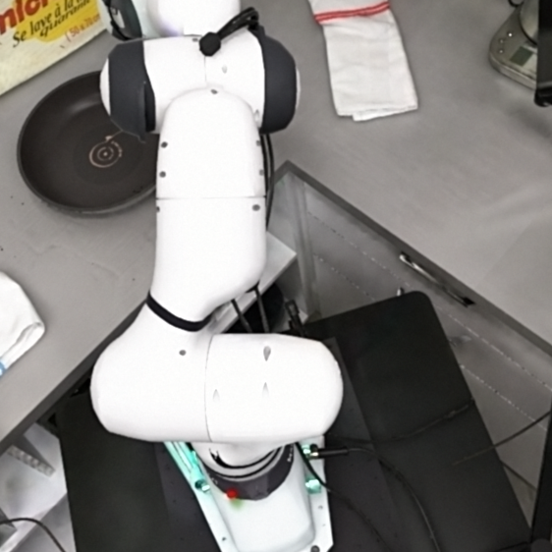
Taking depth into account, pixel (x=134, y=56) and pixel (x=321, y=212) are 82 centimetres apart.
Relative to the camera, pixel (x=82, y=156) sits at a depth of 146 centimetres.
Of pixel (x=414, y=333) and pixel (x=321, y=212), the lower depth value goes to pixel (x=414, y=333).
